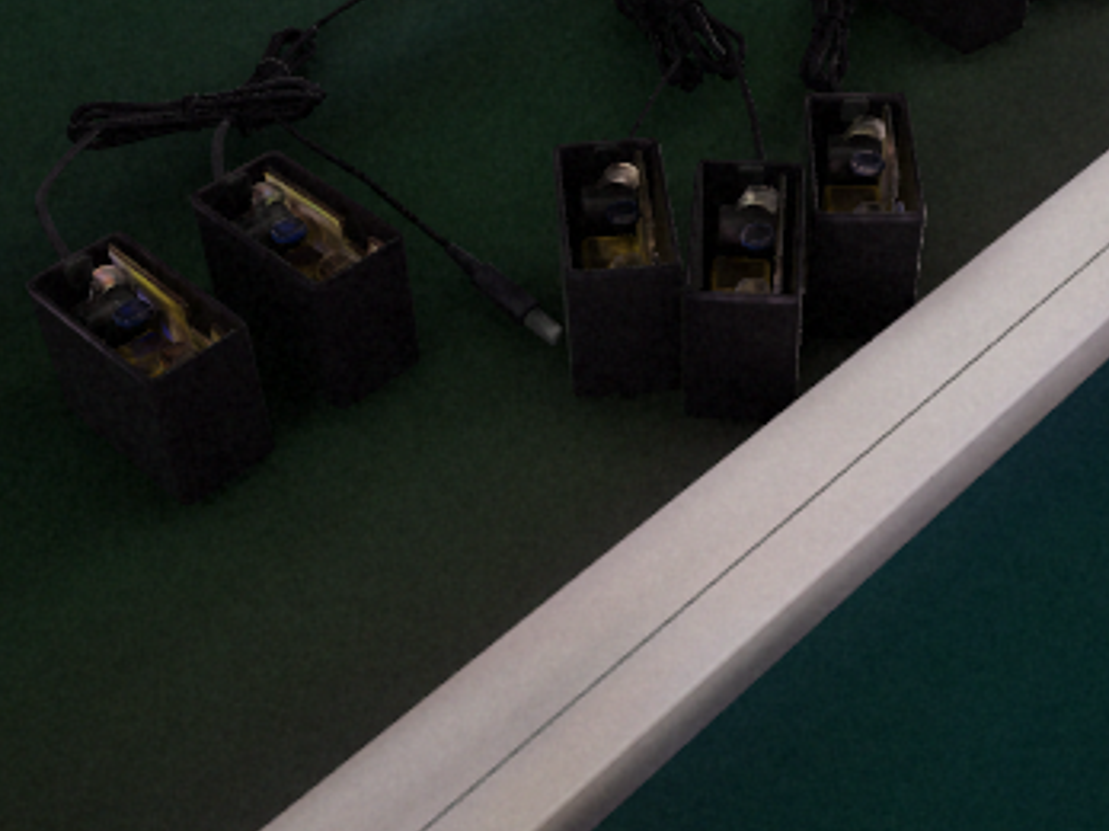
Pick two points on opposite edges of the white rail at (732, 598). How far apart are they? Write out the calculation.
Physical span ≈ 4.0 cm
Edge pixels: (660, 508), (780, 658)
Span in pixels = sqrt((780 - 660)^2 + (658 - 508)^2) = 192 px
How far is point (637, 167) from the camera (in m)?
0.417
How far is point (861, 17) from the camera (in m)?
0.535
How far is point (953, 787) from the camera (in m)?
0.338
